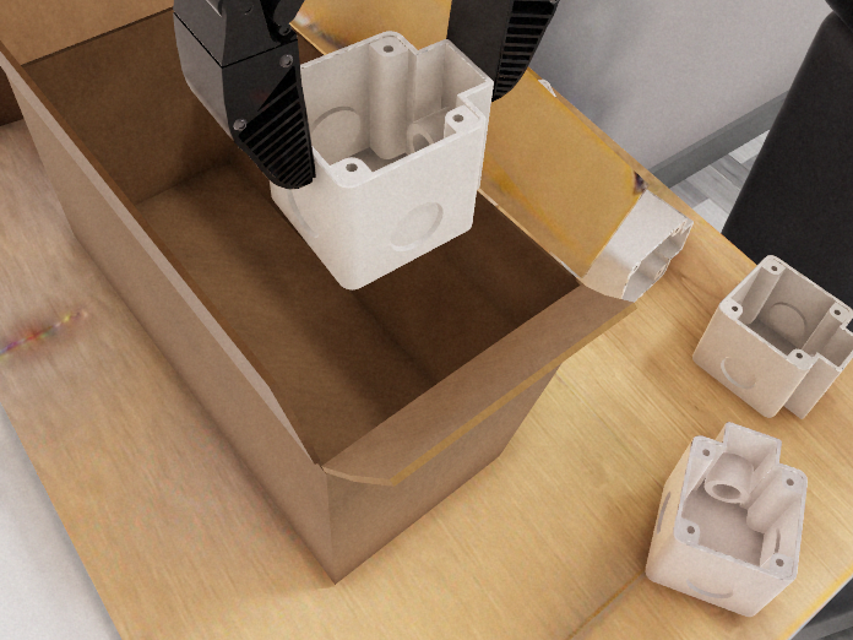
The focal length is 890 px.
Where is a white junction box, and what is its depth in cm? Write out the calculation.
Pixel: (387, 131)
Opposite edges: (359, 287), (397, 33)
Size in the image = sqrt((397 - 359)**2 + (287 - 33)**2) = 257 px
Physical size ~ 8.9 cm
Depth = focal length * physical size / size in the image = 890 * 8.9 / 257 = 30.8 cm
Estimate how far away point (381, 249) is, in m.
0.297
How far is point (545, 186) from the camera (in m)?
0.403
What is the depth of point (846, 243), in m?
0.715
